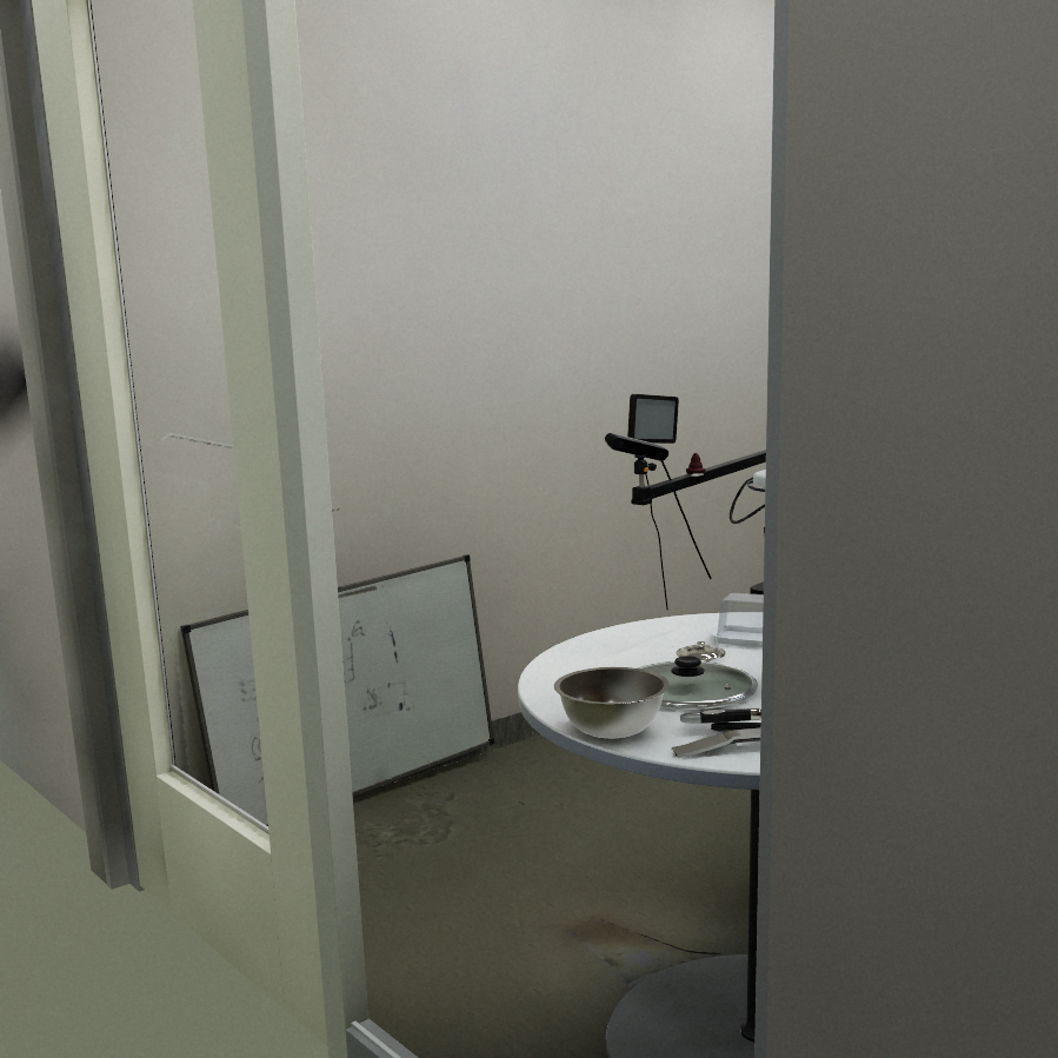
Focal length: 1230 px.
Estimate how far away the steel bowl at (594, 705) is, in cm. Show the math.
Actual size ~ 15.7 cm
Edges: (561, 702), (661, 702)
Apparent size = 661 - 561 = 100 px
Depth = focal length * actual size / apparent size = 1230 * 15.7 / 100 = 193.1 cm
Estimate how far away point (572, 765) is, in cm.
382.6
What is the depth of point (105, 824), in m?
3.043
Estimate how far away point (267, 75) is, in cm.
190.2
